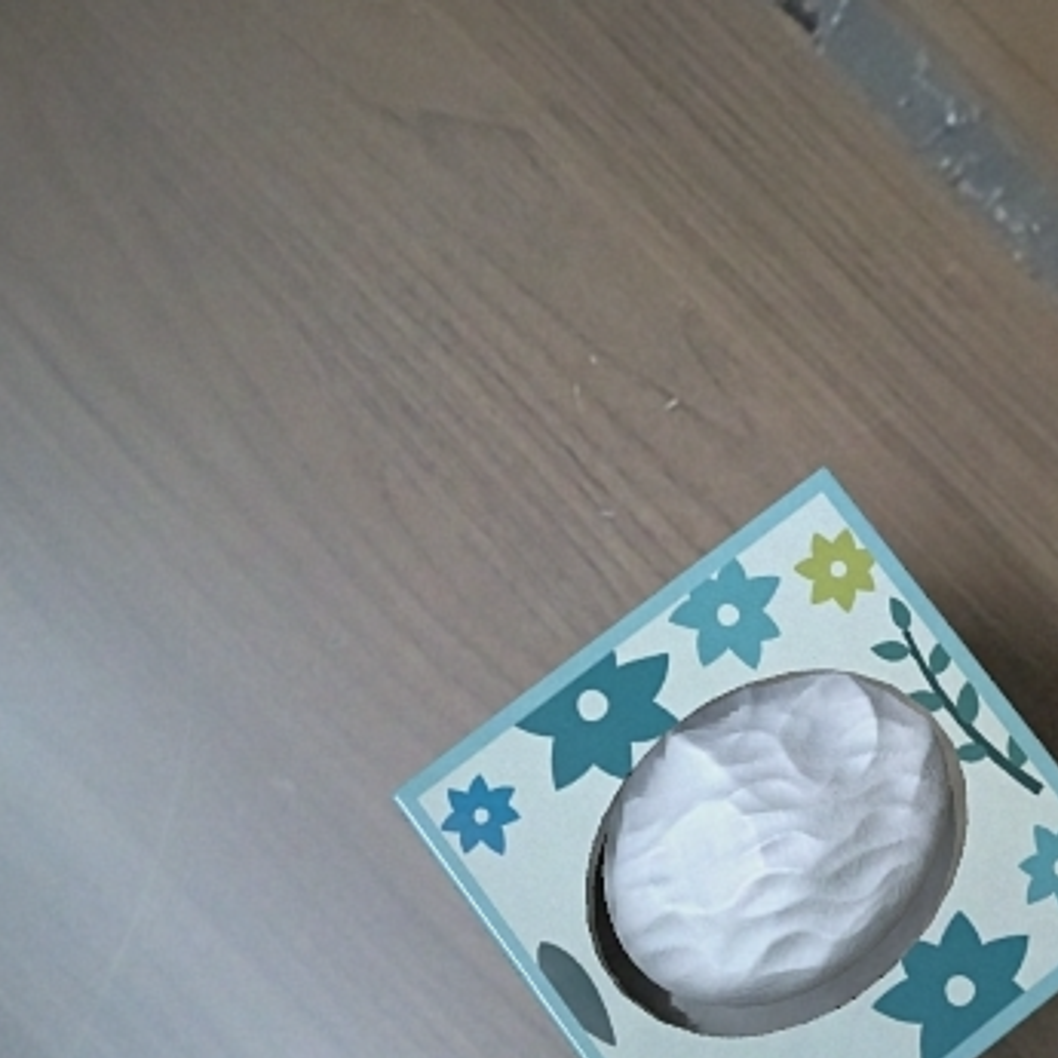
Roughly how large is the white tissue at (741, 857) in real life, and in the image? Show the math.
True size ≈ 7.4 cm
Edges: (612, 922), (944, 756)
Apparent size = √((944 - 612)² + (922 - 756)²) = 371 px
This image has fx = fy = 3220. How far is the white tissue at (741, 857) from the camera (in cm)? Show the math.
Distance = focal length × true size / apparent size = 3220 × 7.4 / 371 = 64.2 cm
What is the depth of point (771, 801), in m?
0.624
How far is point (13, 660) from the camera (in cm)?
76.6
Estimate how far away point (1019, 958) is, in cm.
62.9
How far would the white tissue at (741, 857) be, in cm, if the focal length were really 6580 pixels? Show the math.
Distance = focal length × true size / apparent size = 6580 × 7.4 / 371 = 131.2 cm
